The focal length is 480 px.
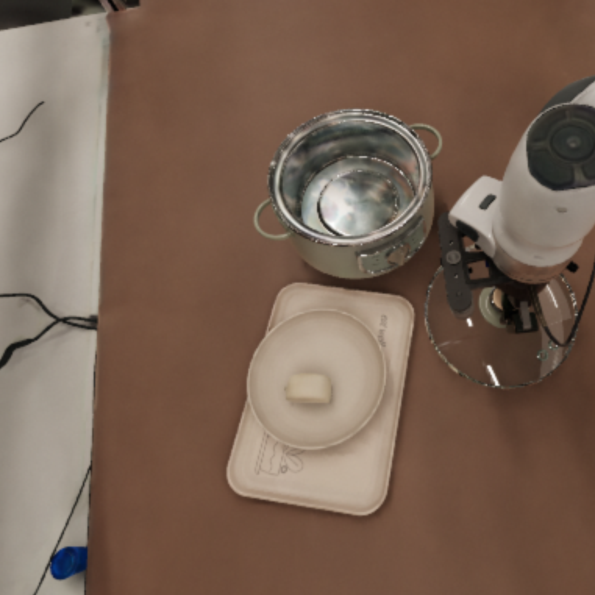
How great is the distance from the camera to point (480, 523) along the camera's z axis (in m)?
0.623

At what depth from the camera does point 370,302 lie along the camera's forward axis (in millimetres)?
762

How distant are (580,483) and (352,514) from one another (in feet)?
1.007

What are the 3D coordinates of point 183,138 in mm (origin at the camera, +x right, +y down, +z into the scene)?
(-197, -311, 979)

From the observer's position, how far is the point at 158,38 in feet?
3.601

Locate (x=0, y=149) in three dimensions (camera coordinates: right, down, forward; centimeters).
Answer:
(-54.7, -30.2, 109.9)

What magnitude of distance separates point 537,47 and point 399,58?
29.0 centimetres

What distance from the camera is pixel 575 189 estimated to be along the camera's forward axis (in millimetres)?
300

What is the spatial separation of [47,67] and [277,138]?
0.570 metres

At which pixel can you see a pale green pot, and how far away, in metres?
[353, 166], 0.807 metres

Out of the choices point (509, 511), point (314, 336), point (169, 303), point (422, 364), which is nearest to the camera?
point (509, 511)

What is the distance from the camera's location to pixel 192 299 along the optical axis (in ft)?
2.786

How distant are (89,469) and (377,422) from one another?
417 millimetres

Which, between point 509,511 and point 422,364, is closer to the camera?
point 509,511

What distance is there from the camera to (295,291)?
2.626 ft

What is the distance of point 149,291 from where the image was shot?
0.874m

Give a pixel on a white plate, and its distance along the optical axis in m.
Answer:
(331, 336), 0.756 m

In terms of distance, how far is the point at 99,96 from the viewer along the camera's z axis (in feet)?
3.608
